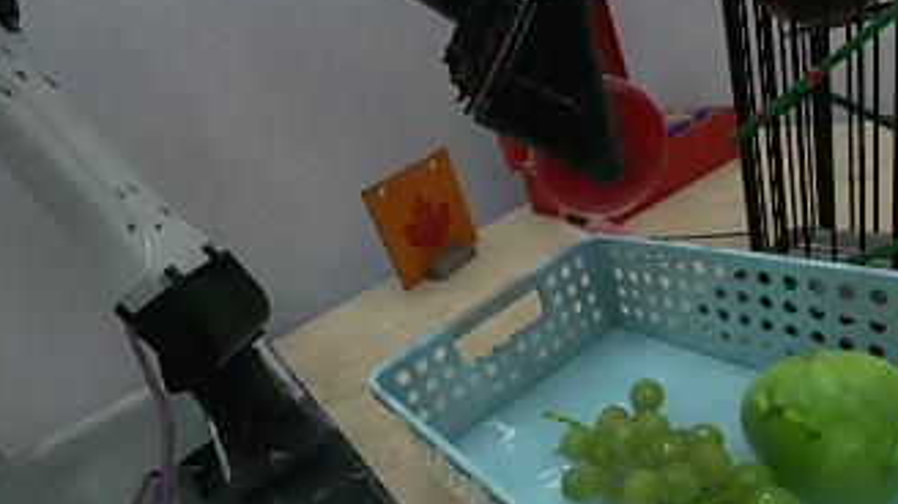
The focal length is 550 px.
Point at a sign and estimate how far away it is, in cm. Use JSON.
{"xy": [425, 217], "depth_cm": 68.4}
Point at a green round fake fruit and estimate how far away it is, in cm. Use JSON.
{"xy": [844, 469], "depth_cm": 22.4}
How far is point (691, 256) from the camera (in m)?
0.35
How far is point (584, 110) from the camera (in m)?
0.26
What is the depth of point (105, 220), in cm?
37.5
